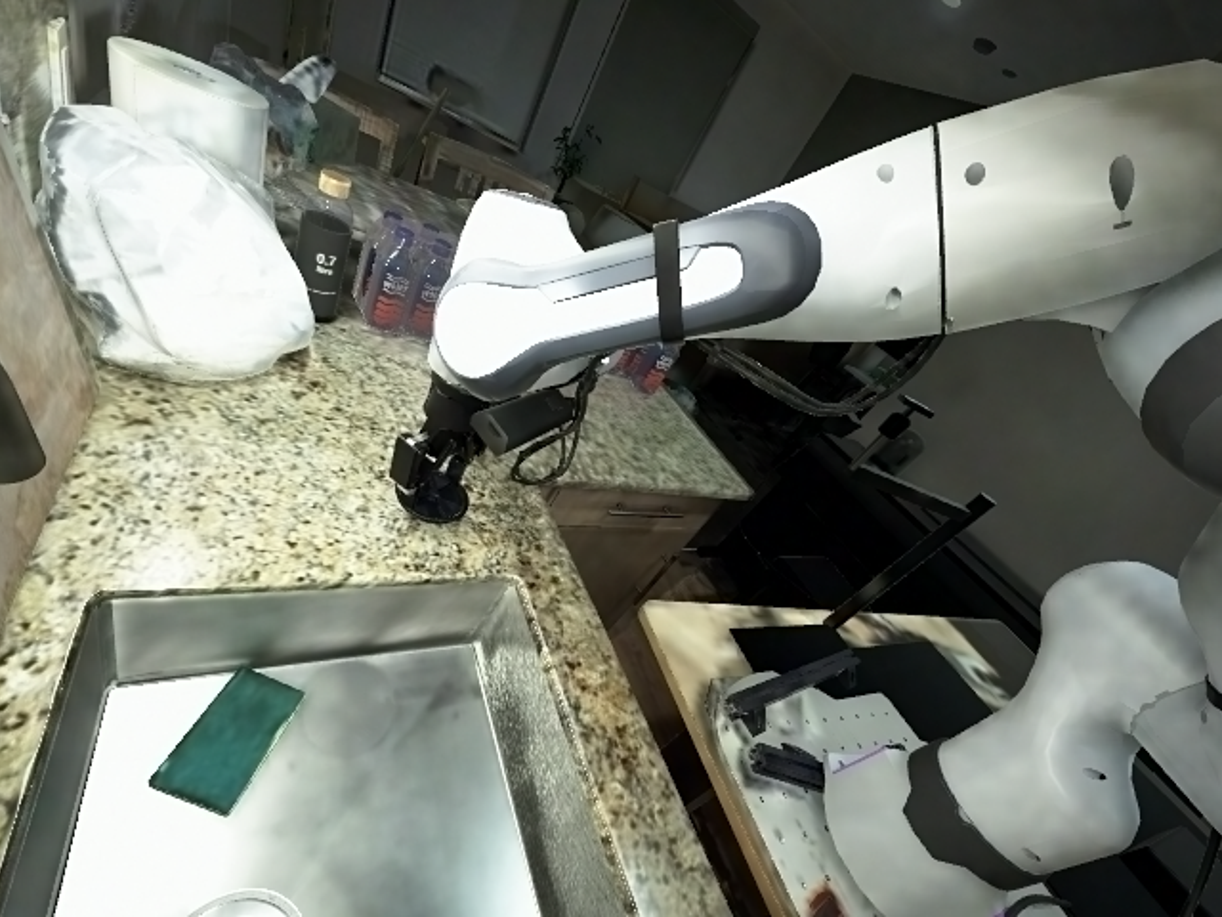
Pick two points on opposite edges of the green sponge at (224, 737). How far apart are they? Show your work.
Physical span ~ 7.7 cm
Endpoints: (196, 719), (263, 763)
Span in pixels = sqrt((263 - 196)**2 + (763 - 719)**2) = 80 px
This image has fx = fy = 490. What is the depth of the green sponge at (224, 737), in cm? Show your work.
Depth = focal length * physical span / span in pixels = 490 * 7.7 / 80 = 47.2 cm
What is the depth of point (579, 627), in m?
0.59
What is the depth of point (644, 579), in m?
1.27
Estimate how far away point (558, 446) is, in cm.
88.0
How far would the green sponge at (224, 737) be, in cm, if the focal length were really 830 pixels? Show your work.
Depth = focal length * physical span / span in pixels = 830 * 7.7 / 80 = 79.9 cm
